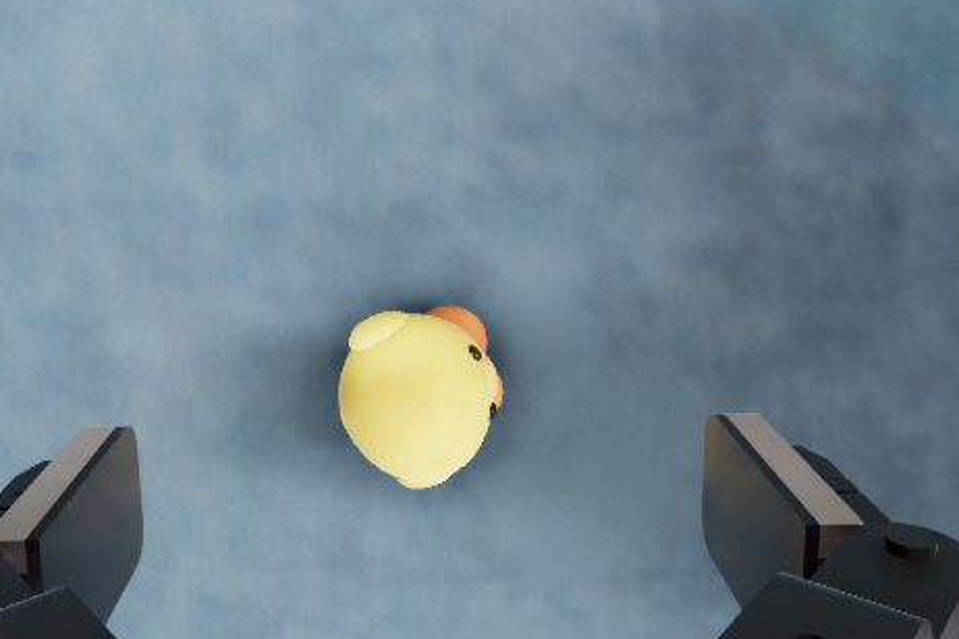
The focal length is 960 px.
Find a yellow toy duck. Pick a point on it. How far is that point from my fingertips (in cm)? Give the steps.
Where the fingertips would meet: at (420, 463), depth ≈ 15.1 cm
Yellow toy duck: at (401, 364), depth ≈ 17.6 cm
Ahead = object depth − fingertip depth = 17.6 − 15.1 = 2.5 cm
Right of the fingertips ≈ -0.3 cm
Down from the fingertips ≈ -1.2 cm
Distance = √(ahead² + right² + down²) = √(2.5² + (-0.3)² + (-1.2)²) = 2.8 cm
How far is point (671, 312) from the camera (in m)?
0.199
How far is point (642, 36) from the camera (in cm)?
19.0
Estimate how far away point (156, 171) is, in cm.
19.5
